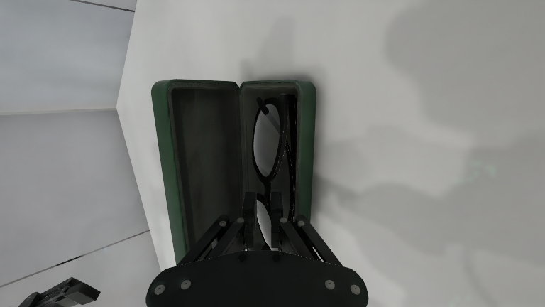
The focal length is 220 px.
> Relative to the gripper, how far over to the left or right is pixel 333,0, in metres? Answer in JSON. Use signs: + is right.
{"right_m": 0.040}
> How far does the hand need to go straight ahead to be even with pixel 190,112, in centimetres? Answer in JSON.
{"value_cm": 3.2}
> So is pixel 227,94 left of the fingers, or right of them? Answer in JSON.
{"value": "left"}
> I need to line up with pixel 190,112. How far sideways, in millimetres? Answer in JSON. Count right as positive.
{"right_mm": -53}
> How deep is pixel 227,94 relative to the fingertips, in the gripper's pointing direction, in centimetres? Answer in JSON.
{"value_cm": 6.0}
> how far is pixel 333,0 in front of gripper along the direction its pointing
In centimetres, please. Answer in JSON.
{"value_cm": 3.0}
